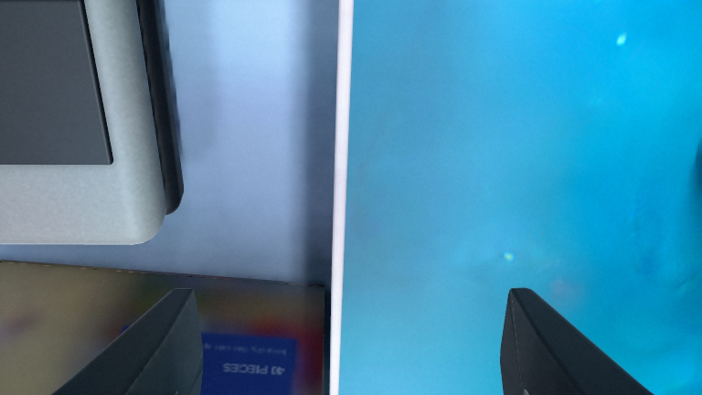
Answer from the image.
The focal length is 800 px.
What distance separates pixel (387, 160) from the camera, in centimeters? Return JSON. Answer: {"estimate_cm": 30.9}
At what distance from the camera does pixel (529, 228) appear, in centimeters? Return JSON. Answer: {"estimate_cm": 32.7}
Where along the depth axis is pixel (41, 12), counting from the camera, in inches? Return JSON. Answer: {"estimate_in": 32.5}
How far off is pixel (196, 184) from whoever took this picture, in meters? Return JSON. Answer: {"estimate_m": 1.192}
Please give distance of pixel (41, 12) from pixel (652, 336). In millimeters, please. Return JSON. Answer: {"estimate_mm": 698}
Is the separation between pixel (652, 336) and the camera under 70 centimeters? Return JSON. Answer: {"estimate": true}
